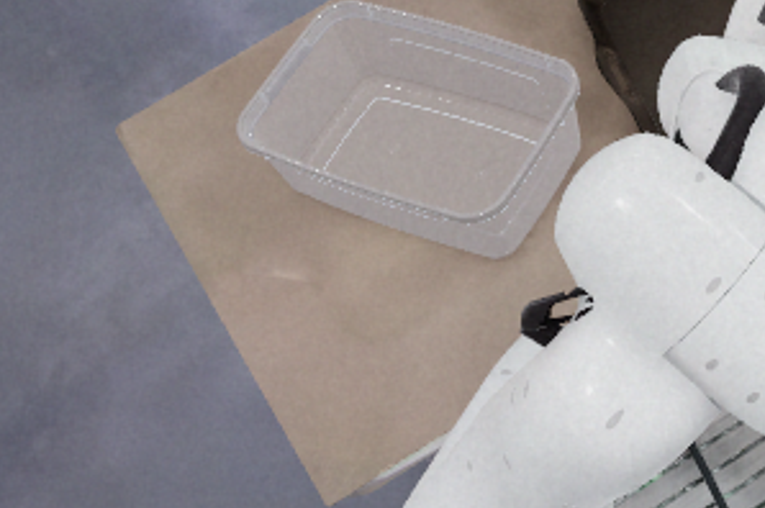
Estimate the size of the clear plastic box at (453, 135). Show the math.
Actual span ≈ 33.5 cm
Edges: (269, 74), (566, 173)
Span in pixels = √((566 - 269)² + (173 - 74)²) = 313 px
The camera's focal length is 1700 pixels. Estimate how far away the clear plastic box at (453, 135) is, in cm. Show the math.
Depth = focal length × actual span / span in pixels = 1700 × 33.5 / 313 = 181.9 cm
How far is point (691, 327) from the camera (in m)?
1.011
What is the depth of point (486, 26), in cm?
189.3
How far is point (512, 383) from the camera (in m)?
1.121
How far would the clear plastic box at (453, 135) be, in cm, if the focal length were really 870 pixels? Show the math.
Depth = focal length × actual span / span in pixels = 870 × 33.5 / 313 = 93.1 cm
